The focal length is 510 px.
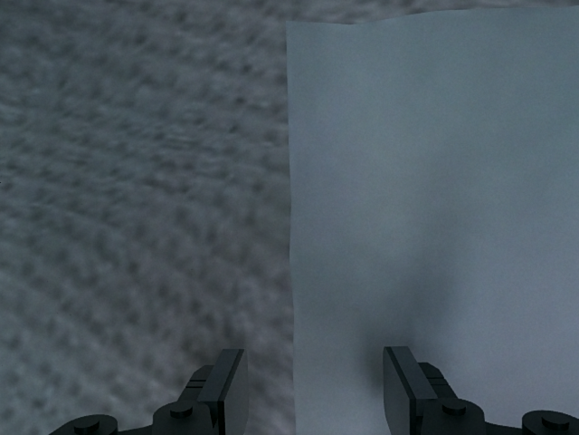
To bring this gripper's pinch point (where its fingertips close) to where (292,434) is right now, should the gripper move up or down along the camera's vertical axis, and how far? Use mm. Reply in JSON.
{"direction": "down", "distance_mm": 21}

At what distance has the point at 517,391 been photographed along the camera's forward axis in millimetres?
159

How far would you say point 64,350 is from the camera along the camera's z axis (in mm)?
164

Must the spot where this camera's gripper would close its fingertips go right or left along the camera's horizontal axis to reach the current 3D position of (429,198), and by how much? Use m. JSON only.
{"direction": "right", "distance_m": 0.035}

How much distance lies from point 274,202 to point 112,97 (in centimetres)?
6.0

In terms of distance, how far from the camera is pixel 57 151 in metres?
0.159

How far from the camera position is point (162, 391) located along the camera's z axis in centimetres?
16.4

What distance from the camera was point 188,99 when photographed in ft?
0.511

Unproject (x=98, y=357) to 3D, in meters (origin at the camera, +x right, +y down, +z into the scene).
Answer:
(-0.062, 0.045, 0.164)

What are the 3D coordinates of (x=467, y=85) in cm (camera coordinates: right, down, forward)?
(5.3, -3.9, 15.2)

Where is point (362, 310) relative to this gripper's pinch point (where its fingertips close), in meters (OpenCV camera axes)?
(0.015, -0.020, 0.011)

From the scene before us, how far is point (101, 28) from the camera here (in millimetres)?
155

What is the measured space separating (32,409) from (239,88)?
4.90 inches

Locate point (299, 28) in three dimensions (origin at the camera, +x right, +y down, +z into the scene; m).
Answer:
(0.003, -0.057, 0.152)

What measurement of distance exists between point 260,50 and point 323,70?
2.0 cm

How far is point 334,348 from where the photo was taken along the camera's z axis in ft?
0.526

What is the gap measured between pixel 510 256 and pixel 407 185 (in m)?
0.039

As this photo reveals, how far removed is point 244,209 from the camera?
158 millimetres

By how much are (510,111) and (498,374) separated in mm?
81

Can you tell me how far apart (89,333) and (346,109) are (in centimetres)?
10.8

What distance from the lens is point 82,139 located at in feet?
0.518

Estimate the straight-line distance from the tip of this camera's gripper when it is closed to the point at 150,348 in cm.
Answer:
5.5
